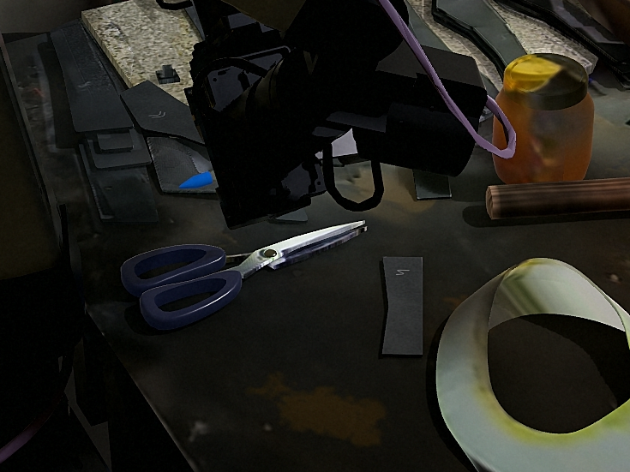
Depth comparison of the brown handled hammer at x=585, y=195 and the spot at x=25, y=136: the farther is the brown handled hammer at x=585, y=195.
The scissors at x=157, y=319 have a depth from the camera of 154 centimeters.
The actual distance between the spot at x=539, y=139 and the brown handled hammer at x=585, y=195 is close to 5 centimeters.
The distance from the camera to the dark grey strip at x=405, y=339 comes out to 154 centimeters.
